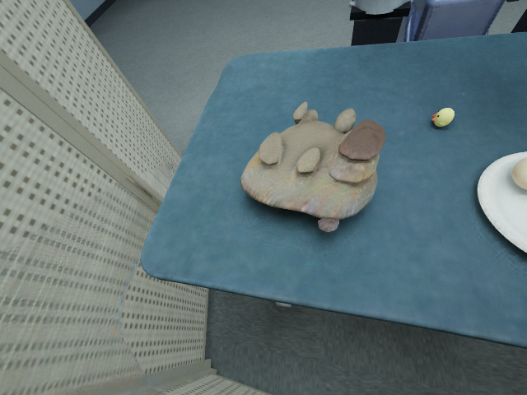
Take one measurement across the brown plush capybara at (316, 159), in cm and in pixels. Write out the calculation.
Real size: about 19.3 cm
Endpoints: (267, 137), (376, 187)
Size in the image = sqrt((376 - 267)^2 + (187 - 137)^2) = 120 px
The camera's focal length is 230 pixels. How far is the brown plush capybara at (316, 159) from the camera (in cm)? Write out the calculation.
Depth = focal length * real size / size in the image = 230 * 19.3 / 120 = 37.0 cm
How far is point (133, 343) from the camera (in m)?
0.57
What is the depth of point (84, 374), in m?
0.44
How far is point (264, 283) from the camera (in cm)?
38.5
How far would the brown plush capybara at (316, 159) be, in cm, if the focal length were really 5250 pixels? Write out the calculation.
Depth = focal length * real size / size in the image = 5250 * 19.3 / 120 = 844.4 cm
